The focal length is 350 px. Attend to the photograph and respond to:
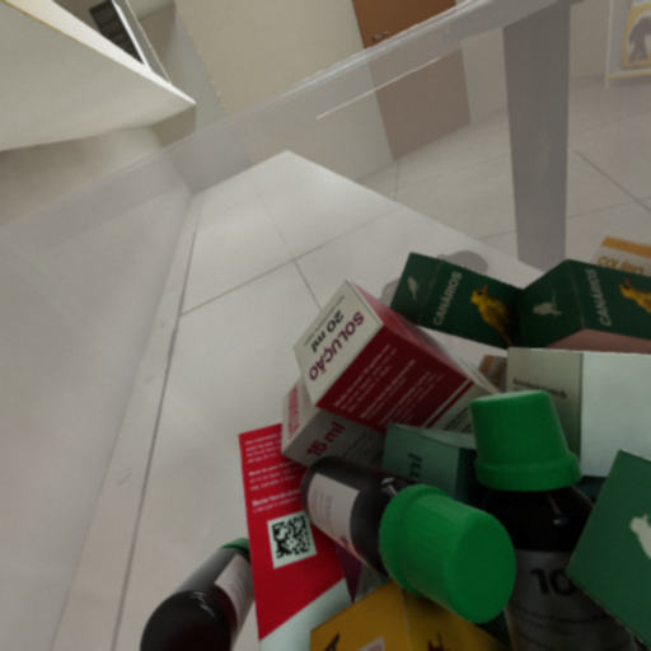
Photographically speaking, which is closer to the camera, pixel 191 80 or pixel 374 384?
pixel 374 384

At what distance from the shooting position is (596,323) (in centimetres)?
11.4

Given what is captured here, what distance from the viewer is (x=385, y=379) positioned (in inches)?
4.91

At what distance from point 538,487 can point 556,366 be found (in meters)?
0.036

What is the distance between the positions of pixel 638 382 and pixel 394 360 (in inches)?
2.51

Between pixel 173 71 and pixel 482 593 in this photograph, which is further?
pixel 173 71

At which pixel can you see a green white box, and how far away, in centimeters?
[487, 309], 14.6 centimeters

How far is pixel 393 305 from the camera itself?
15.9 centimetres

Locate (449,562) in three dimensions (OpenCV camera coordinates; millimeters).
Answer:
(24, 45, 67)

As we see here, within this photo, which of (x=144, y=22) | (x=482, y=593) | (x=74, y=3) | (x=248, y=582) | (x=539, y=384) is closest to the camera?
(x=482, y=593)

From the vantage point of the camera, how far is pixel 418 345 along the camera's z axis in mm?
123

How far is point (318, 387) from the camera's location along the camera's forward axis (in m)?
0.123

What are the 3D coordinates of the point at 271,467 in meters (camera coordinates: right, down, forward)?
(-0.023, 0.061, 0.151)

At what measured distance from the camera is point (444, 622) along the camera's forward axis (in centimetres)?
8.5

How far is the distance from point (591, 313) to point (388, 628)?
10.9 cm

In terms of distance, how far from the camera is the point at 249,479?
0.482 feet

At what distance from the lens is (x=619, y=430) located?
0.087 meters

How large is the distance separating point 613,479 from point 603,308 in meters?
0.070
